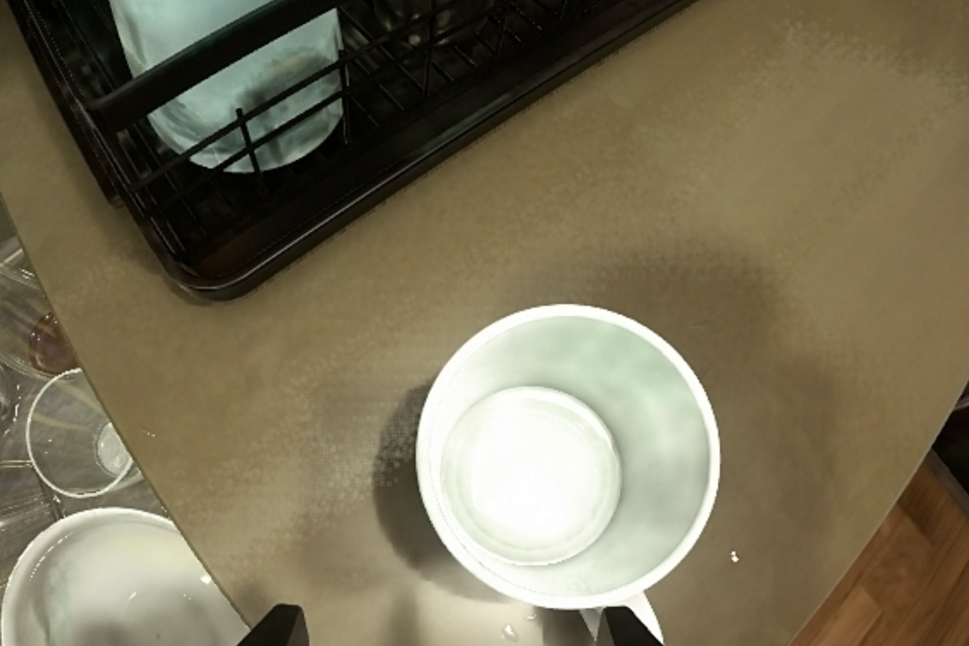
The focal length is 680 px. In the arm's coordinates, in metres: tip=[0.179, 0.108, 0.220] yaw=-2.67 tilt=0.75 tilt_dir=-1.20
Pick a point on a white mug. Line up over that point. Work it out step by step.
White mug: pixel (559, 457)
Where the gripper would land: (421, 584)
Offset right in the picture ≈ 0.051 m
Offset up in the picture ≈ 0.047 m
Picture right, in the arm's axes = (cos(yaw), sin(yaw)) = (cos(-2.67), sin(-2.67)) = (-0.891, -0.454)
Picture up, in the arm's axes = (-sin(yaw), cos(yaw)) = (0.454, -0.891)
Move = offset right × picture right + offset up × picture up = 0.051 × (-0.891, -0.454) + 0.047 × (0.454, -0.891) = (-0.024, -0.065) m
Target = tip + move = (0.179, 0.108) + (-0.024, -0.065) = (0.155, 0.043) m
Length of the move = √((-0.024)² + (-0.065)²) = 0.069 m
Lined up to begin with (within 0.02 m)? 0.069 ≥ 0.02, so no
